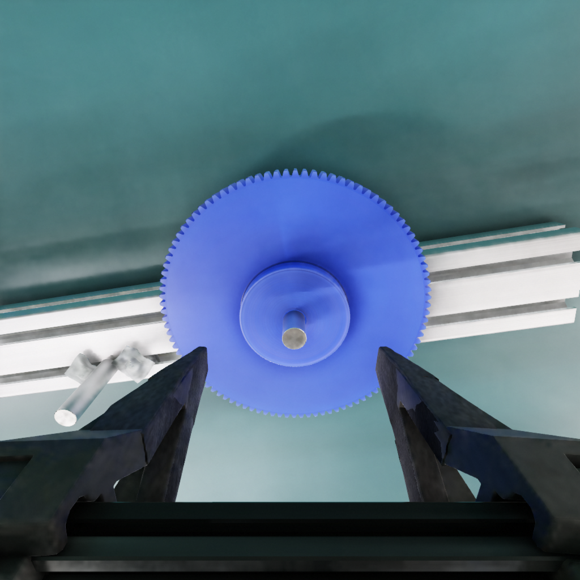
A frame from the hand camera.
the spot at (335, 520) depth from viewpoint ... 0.06 m
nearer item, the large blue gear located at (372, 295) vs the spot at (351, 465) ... the large blue gear located at (372, 295)
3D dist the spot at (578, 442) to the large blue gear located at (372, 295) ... 0.12 m
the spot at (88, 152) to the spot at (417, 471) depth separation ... 0.10 m
